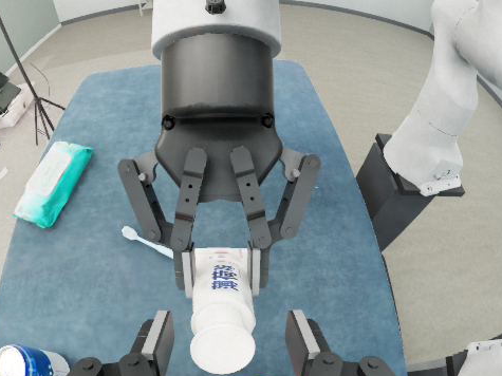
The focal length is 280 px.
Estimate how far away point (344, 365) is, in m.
0.098
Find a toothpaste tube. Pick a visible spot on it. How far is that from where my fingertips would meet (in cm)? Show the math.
Where the fingertips would meet: pixel (229, 326), depth ≈ 14.1 cm
Toothpaste tube: pixel (221, 273), depth ≈ 18.1 cm
Ahead = object depth − fingertip depth = 18.1 − 14.1 = 4.0 cm
Right of the fingertips ≈ -0.5 cm
Down from the fingertips ≈ -2.2 cm
Total distance = √(ahead² + right² + down²) = √(4.0² + (-0.5)² + (-2.2)²) = 4.6 cm
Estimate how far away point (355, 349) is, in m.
0.346
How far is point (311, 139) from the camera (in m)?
0.568
